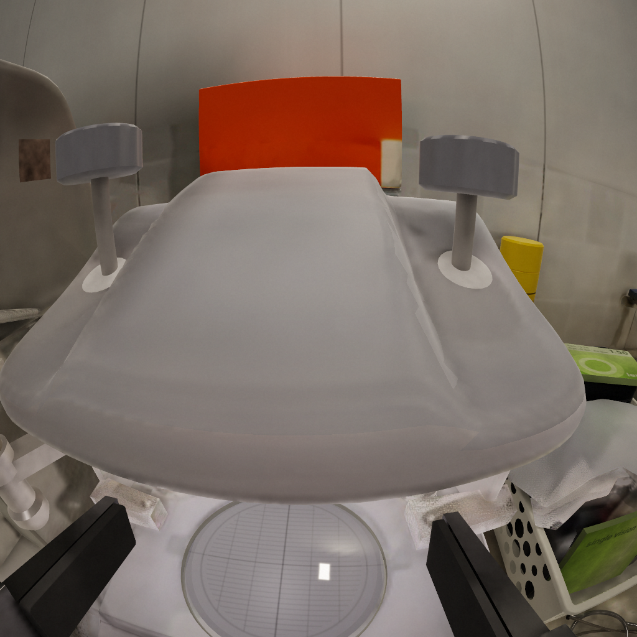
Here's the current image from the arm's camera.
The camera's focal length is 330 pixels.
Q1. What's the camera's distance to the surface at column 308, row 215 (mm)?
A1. ~73mm.

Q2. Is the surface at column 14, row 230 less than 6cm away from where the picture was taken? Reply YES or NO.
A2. NO.

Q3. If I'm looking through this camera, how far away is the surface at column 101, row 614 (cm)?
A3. ~6.1cm.

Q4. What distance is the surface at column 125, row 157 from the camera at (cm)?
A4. ~7.5cm.

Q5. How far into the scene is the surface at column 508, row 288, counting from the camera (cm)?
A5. ~8.3cm.

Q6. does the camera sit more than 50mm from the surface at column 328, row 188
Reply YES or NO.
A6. YES.

